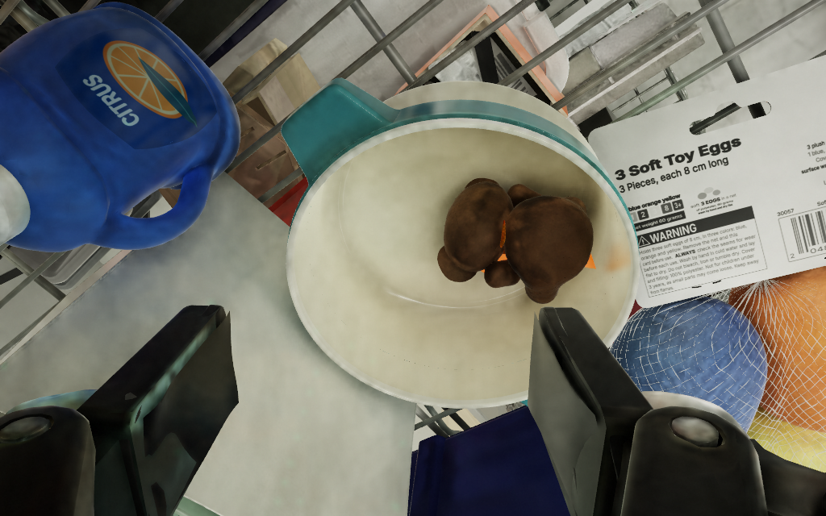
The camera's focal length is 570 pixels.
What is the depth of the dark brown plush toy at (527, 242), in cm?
22.6
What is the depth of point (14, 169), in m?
0.144
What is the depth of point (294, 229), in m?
0.195
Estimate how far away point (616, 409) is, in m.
0.070
